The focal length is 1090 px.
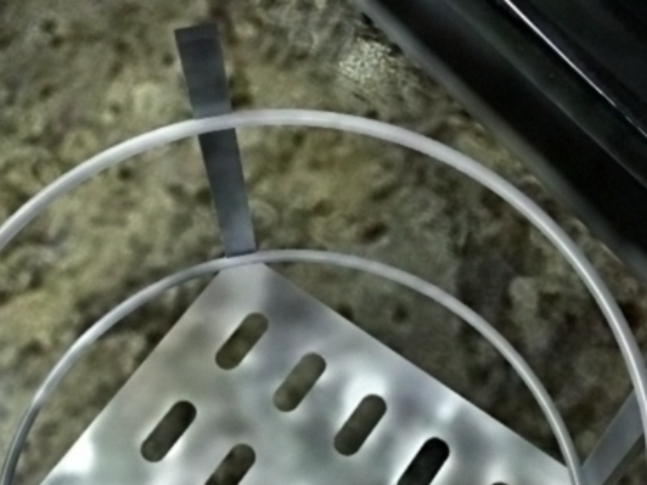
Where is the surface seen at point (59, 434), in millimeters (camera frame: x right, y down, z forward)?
(-67, 48, 276)

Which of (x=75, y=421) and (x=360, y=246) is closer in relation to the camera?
(x=75, y=421)

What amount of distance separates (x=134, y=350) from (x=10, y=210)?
5.8cm

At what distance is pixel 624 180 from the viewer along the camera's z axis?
0.272 meters

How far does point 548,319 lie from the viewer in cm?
28.9

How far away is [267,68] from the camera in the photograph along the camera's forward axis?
0.330 metres

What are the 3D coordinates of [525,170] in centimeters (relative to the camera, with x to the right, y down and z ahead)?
(5.8, -2.1, 31.1)

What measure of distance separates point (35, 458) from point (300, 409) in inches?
2.98

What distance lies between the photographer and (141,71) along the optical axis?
0.330 m

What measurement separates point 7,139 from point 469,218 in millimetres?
136

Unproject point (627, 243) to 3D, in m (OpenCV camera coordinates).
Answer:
(0.081, 0.000, 0.288)

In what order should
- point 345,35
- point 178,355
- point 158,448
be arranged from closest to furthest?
point 178,355 → point 158,448 → point 345,35

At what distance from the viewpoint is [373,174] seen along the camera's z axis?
311mm

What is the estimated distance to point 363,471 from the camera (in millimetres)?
236

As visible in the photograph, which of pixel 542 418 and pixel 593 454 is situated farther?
pixel 542 418

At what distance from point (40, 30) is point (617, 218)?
0.603ft

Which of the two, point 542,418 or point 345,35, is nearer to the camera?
point 542,418

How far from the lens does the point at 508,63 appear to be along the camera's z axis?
286mm

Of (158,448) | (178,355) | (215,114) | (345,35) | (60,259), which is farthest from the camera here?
(345,35)

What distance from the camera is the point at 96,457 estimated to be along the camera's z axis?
24.0 centimetres

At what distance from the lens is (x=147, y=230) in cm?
30.4

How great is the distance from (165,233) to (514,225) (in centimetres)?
9.7

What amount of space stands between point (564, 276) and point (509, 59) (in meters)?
0.061
